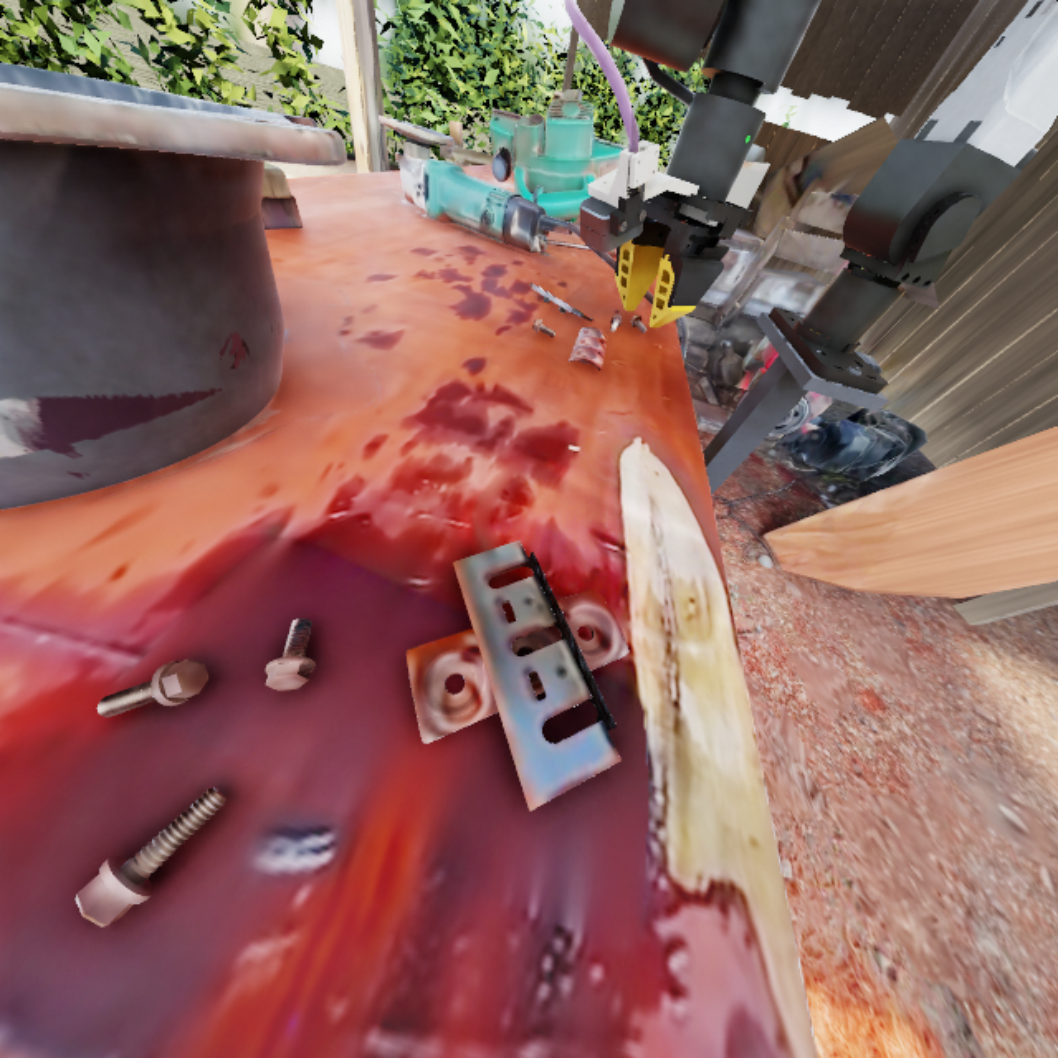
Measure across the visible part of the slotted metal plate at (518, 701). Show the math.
Real size ≈ 3.2 cm
Edge pixels: (491, 685), (583, 657)
Size in pixels = √((583 - 491)² + (685 - 657)²) = 96 px
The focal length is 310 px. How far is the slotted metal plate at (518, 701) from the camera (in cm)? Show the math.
Depth = focal length × real size / size in pixels = 310 × 3.2 / 96 = 10.3 cm
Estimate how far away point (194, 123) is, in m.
0.07
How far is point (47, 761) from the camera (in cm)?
8.0
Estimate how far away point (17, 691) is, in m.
0.09
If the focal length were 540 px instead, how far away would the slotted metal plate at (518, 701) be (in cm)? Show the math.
Depth = focal length × real size / size in pixels = 540 × 3.2 / 96 = 18.0 cm
